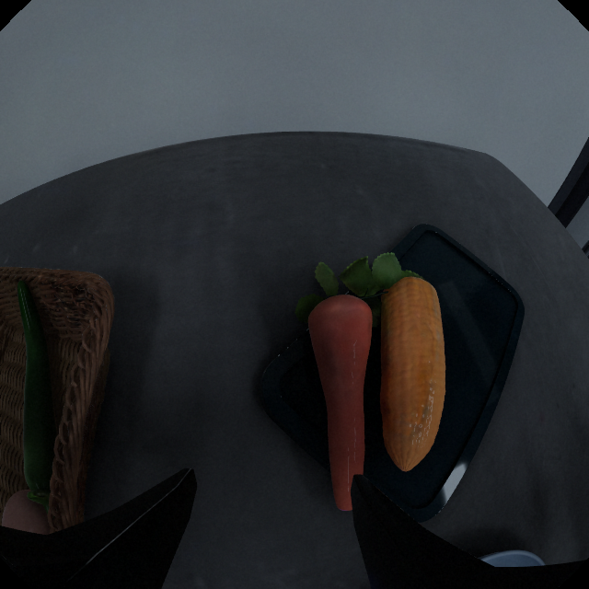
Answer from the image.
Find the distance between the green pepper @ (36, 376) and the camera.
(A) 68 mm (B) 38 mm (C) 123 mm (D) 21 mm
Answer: C
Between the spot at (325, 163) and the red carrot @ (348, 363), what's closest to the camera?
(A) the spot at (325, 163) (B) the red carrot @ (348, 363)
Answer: B
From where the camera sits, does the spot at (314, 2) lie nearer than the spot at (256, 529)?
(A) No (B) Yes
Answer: A
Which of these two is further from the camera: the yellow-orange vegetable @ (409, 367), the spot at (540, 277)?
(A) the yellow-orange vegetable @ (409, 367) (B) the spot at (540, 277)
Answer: B
